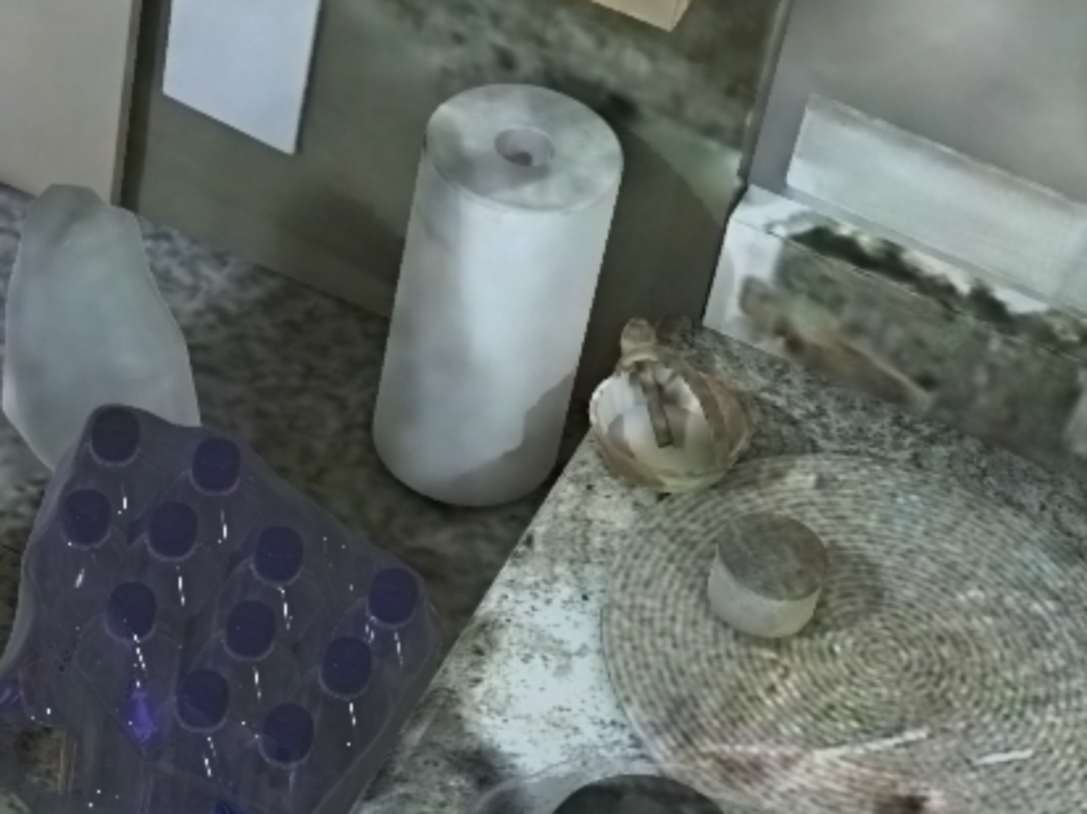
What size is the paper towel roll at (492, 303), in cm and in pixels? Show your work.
Physical span ≈ 31.0 cm
Endpoints: (453, 502), (536, 87)
Span in pixels = √((536 - 453)² + (502 - 87)²) = 423 px
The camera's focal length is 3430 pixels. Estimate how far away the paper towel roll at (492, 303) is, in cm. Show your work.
Depth = focal length · physical span / span in pixels = 3430 · 31.0 / 423 = 251.4 cm
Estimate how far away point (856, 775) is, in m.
2.157
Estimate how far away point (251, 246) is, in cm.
259.2
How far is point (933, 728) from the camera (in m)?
2.199
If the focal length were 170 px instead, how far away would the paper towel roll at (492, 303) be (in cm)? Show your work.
Depth = focal length · physical span / span in pixels = 170 · 31.0 / 423 = 12.5 cm
